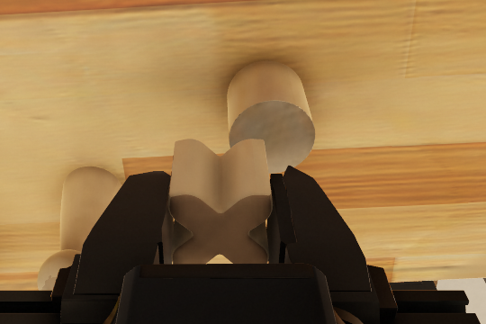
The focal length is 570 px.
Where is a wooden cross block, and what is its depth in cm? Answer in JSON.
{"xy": [203, 215], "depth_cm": 13.7}
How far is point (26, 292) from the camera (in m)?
0.118
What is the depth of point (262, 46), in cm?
20.3
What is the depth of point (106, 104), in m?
0.216
